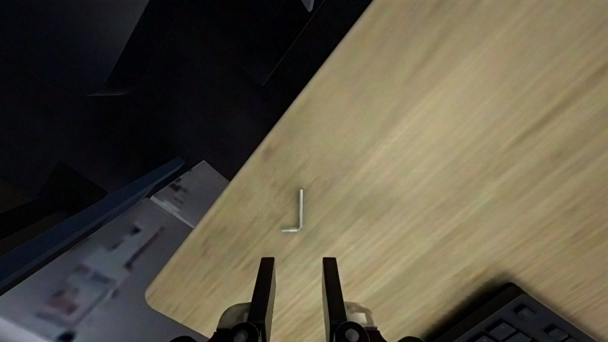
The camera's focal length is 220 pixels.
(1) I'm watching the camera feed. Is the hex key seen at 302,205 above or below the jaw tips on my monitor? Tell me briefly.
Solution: The hex key seen at 302,205 appears above the jaw tips in the picture.
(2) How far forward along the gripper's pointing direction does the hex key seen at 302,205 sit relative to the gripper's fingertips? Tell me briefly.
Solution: About 46 mm, forward only.
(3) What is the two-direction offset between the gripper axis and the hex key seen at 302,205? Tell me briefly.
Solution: Go 2 mm right and 16 mm up.
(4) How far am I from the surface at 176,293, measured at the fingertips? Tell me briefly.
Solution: The surface at 176,293 is 138 mm away.
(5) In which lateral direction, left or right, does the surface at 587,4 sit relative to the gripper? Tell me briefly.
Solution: Looks like right.
